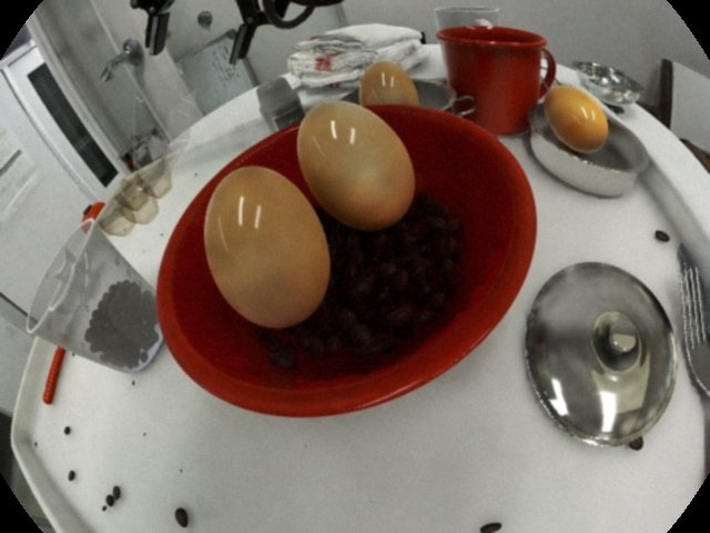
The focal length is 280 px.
1. Between the spot at pixel (227, 215) and the clear jug at (104, 305), how far is it? Reply in plain English.
A straight line from the clear jug at (104, 305) to the spot at pixel (227, 215) would be 11.0cm long.
2. How far does the camera sit from the clear jug at (104, 305)? Reply in plain English.
From the viewpoint of this photo, the clear jug at (104, 305) is 11.1cm away.
3. How far does the camera sit from the spot at pixel (580, 262)? Reply in plain English.
The z-distance from the camera to the spot at pixel (580, 262) is 11.7cm.
